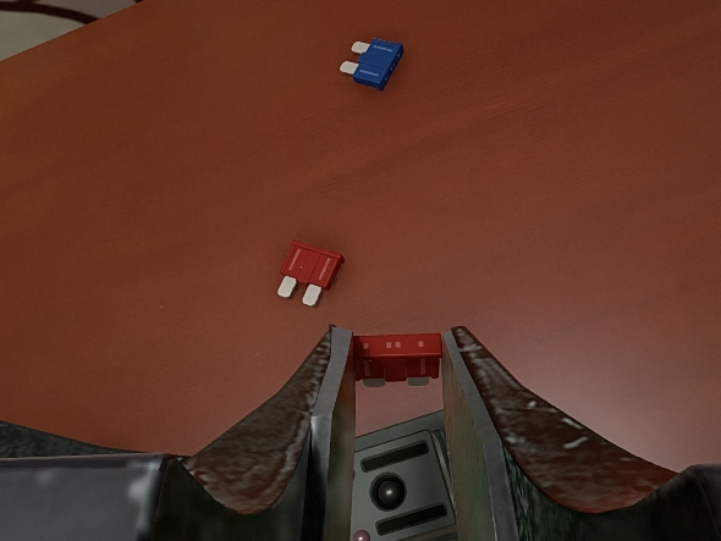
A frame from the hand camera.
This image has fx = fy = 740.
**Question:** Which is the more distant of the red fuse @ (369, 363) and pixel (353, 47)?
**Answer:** pixel (353, 47)

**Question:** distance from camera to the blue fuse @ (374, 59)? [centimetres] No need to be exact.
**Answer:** 28

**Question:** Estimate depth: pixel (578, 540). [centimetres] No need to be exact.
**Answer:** 6

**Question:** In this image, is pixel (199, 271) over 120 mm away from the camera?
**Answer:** yep

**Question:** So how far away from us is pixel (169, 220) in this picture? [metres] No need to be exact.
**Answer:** 0.28

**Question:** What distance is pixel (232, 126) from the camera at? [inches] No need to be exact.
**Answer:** 11

